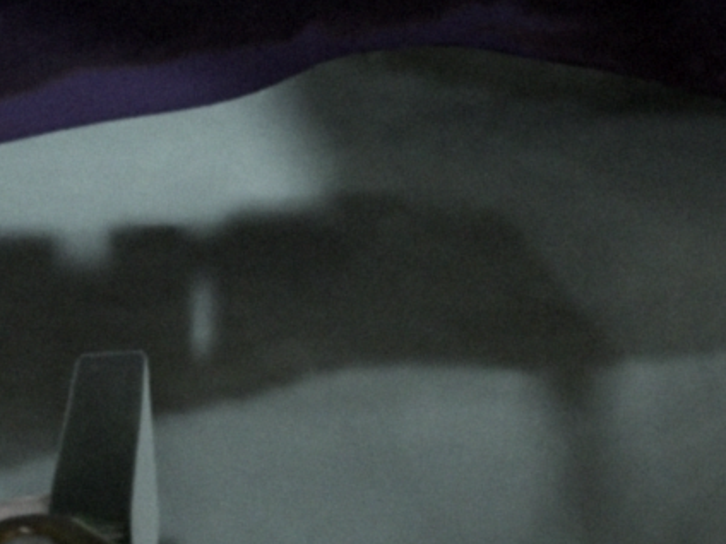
the surface at (x=389, y=361) z-depth - 19.4cm.
z offset the surface at (x=564, y=366) from the surface at (x=89, y=466) - 6.4cm.
depth to the surface at (x=300, y=342) - 19.4cm.
the surface at (x=536, y=35) distance to camera - 13.8cm.
the surface at (x=456, y=221) z-depth - 19.8cm.
the surface at (x=485, y=438) depth estimate - 19.3cm.
the surface at (x=456, y=221) ↔ the surface at (x=564, y=366) distance - 2.5cm.
